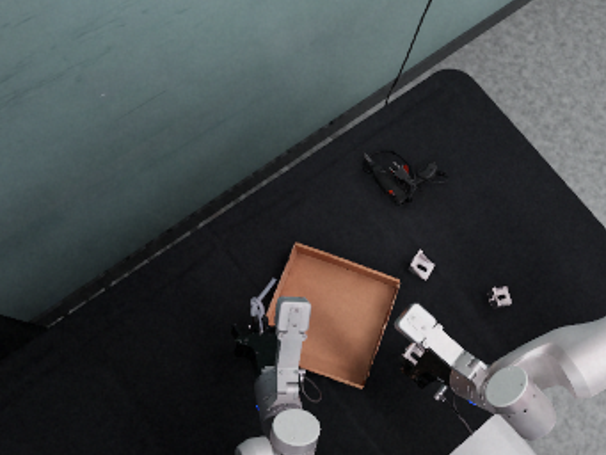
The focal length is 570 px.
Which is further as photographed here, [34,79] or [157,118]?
[157,118]

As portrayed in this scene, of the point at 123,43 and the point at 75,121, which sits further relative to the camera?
the point at 75,121

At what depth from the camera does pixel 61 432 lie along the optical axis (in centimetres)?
99.8

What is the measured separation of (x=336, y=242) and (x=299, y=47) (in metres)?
0.56

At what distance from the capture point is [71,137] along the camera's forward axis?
1177 mm

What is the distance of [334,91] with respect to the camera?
1.73 m

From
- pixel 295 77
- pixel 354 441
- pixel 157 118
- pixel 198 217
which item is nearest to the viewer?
pixel 354 441

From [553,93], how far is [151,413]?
67.69 inches

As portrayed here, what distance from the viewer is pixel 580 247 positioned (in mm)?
1060

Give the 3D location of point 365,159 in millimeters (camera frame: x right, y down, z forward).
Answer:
(125, -133, 1127)

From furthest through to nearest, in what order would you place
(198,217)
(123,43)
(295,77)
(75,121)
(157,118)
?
(198,217)
(295,77)
(157,118)
(75,121)
(123,43)

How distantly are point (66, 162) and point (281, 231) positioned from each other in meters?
0.46

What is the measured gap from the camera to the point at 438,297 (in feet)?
3.43

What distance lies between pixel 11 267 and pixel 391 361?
922 millimetres

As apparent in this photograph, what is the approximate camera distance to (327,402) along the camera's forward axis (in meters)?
1.00

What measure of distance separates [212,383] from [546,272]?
2.127 feet

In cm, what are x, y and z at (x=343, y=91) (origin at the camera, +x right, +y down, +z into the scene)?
(13.0, -40.8, 176.4)

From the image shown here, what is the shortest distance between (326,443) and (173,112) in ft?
2.51

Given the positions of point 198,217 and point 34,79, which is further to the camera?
point 198,217

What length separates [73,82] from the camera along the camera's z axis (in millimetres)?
1059

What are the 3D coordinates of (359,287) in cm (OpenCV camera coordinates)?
(10.7, 11.0, 105.4)

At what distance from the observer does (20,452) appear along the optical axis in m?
0.99

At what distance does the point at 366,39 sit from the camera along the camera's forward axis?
1.58m
